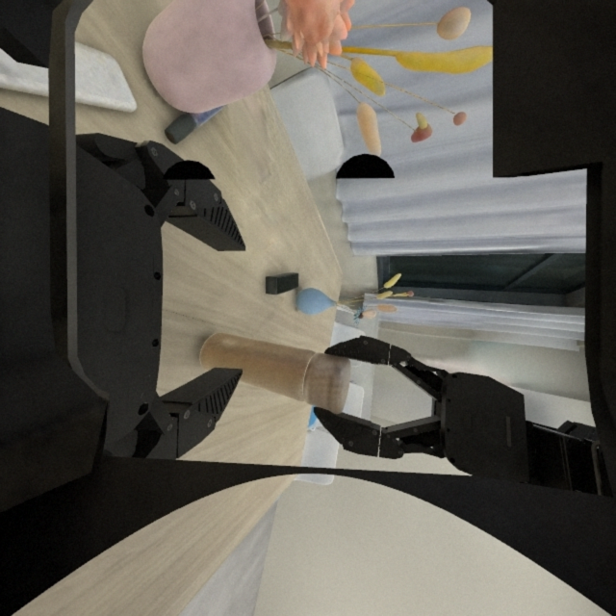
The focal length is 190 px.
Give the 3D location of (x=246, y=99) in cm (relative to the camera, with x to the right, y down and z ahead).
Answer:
(-11.2, -38.3, 35.4)

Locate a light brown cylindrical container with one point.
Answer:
[269, 365]

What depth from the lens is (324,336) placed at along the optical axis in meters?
0.947

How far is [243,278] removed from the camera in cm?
39.6

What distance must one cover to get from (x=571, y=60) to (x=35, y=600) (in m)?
0.442

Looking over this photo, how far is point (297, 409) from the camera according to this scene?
732 mm

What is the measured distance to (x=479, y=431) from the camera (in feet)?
0.532

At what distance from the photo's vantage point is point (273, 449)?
59.1cm

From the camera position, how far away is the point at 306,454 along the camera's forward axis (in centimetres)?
169.1

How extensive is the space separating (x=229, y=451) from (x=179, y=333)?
11.73 inches

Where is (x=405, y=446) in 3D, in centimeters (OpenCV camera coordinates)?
(9.6, 13.6, 19.0)

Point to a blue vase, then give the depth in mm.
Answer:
(306, 304), 575 mm

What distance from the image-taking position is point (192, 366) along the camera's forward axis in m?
0.311

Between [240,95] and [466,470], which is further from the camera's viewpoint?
[240,95]

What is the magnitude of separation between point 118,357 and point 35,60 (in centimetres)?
6.3

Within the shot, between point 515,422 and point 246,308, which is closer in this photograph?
point 515,422

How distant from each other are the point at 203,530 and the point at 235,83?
2.257 feet

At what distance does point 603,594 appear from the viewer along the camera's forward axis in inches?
0.31

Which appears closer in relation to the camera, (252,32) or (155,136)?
(252,32)
